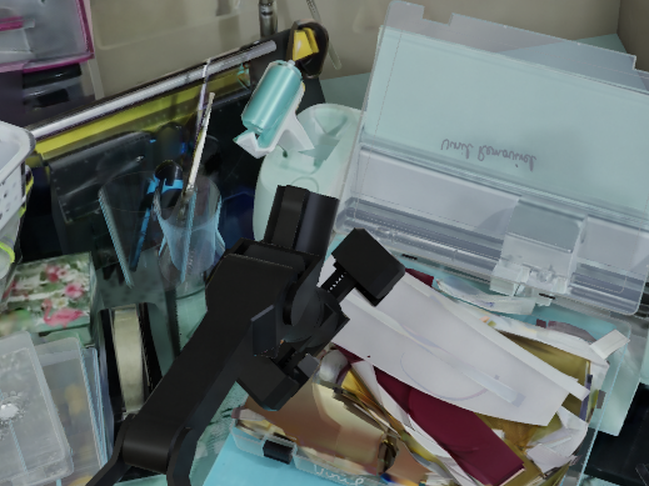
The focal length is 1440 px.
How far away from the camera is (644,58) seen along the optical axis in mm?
1847

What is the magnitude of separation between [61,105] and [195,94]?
0.153 metres

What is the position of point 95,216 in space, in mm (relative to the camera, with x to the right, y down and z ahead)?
(-265, -30, 1672)

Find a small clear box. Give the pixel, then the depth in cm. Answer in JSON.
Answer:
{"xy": [21, 456], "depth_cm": 133.8}

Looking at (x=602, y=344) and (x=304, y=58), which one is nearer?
(x=602, y=344)

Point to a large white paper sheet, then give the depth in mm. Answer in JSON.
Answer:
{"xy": [517, 372], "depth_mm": 1424}

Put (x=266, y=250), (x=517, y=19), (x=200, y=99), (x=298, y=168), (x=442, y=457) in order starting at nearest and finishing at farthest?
1. (x=266, y=250)
2. (x=442, y=457)
3. (x=298, y=168)
4. (x=200, y=99)
5. (x=517, y=19)

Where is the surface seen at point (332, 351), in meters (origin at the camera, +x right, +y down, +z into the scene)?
(0.008, 0.111, 1.462)

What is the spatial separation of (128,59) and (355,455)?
0.680 meters

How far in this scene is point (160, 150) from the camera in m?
1.681

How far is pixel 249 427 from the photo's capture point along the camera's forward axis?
143.0 centimetres

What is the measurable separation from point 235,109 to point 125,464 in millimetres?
722

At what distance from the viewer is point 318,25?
168.3cm

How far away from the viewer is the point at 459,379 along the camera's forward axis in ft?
4.675

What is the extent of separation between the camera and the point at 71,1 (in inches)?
61.39

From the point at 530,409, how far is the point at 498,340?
8.4 cm

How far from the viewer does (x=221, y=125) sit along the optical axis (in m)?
1.701

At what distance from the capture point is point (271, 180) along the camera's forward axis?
155.4cm

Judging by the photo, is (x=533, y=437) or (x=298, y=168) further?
(x=298, y=168)
